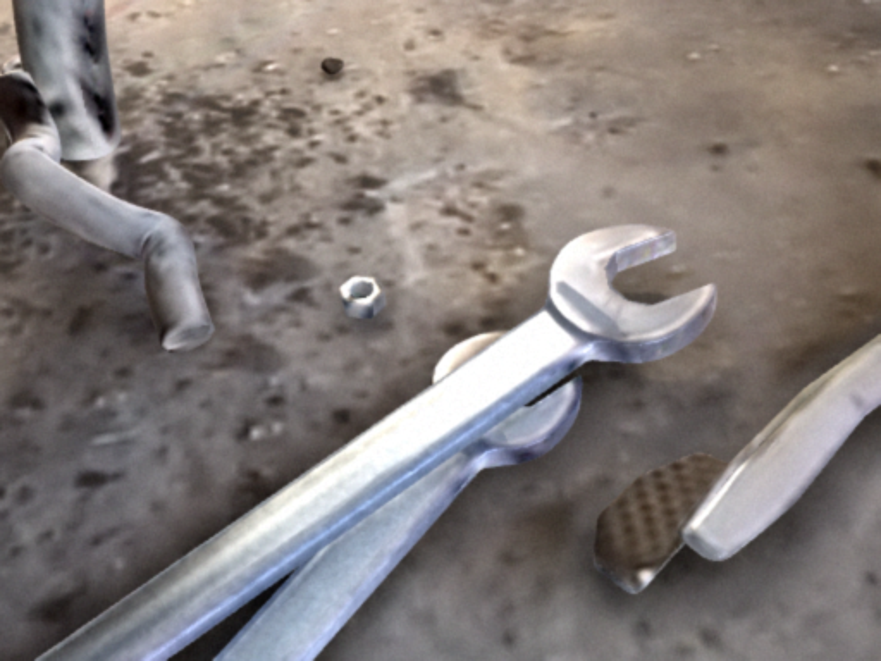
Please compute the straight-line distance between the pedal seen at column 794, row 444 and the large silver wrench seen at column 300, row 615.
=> 103 millimeters
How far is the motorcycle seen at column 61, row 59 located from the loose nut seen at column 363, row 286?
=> 107 millimeters
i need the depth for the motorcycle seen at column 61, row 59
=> 277 millimeters
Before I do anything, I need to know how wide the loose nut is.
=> 11 millimeters
